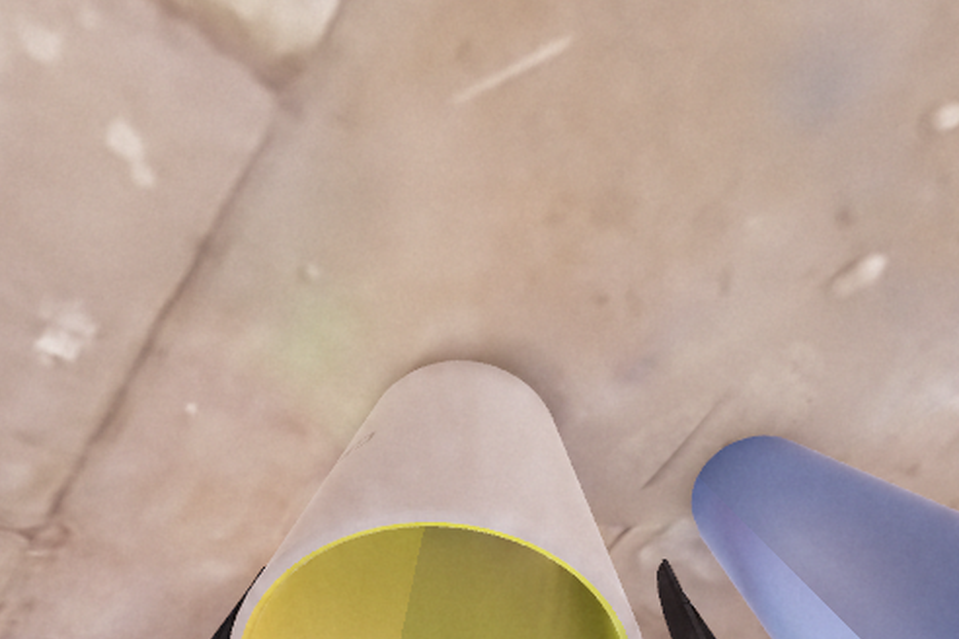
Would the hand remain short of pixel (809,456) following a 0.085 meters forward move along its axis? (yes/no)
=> no
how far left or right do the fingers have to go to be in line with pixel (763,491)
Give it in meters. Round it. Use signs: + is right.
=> +0.10
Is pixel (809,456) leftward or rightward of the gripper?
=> right
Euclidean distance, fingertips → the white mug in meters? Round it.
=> 0.06
